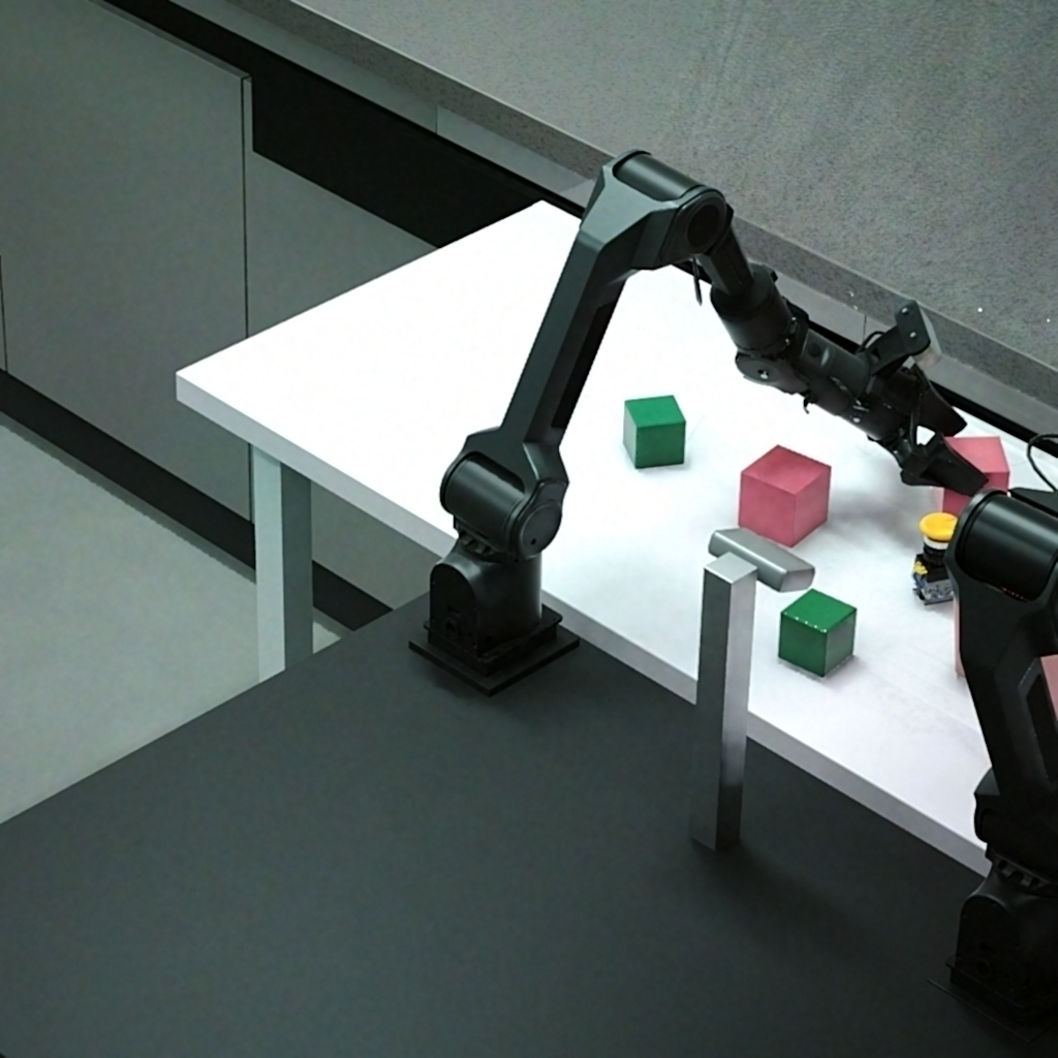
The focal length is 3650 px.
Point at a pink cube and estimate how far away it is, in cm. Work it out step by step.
Location: (777, 501)
Edge pixels: (766, 538), (801, 453)
Size in pixels = sqrt((801 - 766)**2 + (538 - 453)**2) = 92 px
Real size ~ 8.3 cm
Depth = focal length * real size / size in pixels = 3650 * 8.3 / 92 = 329.3 cm
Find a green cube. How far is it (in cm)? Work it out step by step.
Location: (807, 646)
Edge pixels: (801, 668), (832, 596)
Size in pixels = sqrt((832 - 801)**2 + (668 - 596)**2) = 78 px
Real size ~ 6.7 cm
Depth = focal length * real size / size in pixels = 3650 * 6.7 / 78 = 313.5 cm
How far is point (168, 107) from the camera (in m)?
4.237
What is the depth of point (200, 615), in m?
4.455
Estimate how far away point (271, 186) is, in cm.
415.2
